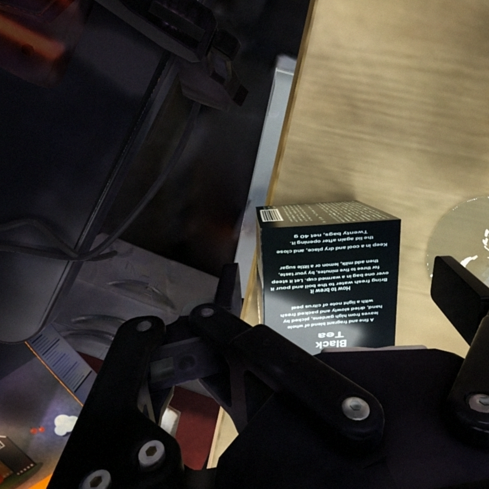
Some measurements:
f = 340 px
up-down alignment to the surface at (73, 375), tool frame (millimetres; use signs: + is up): -224
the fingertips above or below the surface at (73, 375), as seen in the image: above
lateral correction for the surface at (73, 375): left
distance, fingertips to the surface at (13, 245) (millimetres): 166
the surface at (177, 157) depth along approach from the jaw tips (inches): 1.0
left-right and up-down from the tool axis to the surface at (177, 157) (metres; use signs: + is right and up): -0.076, 0.050
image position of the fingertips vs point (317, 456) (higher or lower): higher
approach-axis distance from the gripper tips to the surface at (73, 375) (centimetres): 16.8
